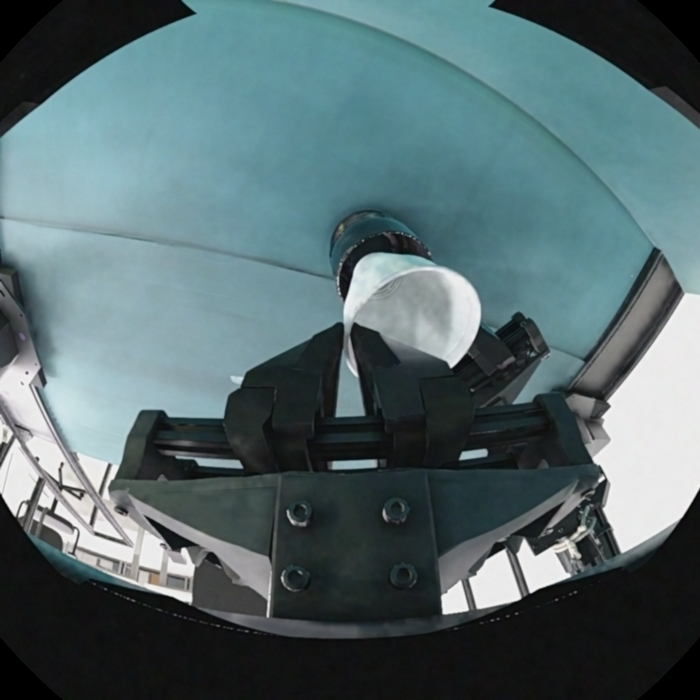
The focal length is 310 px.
Question: Which of the black container seen at (396, 230) and the spot at (542, 350) is at the front, depth-wise?
Answer: black container seen at (396, 230)

Question: Verify: the spot at (490, 310) has smaller depth from the camera than the spot at (558, 198). (Y/N)
Answer: N

Question: The spot at (569, 256) and the spot at (197, 499): which one is nearer to the camera?
Answer: spot at (197, 499)

Question: Work out how far the spot at (256, 248) is from the camera's viewpoint. [millimeters] Digits only.
Answer: 263

Question: Please tell me the depth of the spot at (379, 59) as seen from the camera. [millimeters] Digits only.
Answer: 170

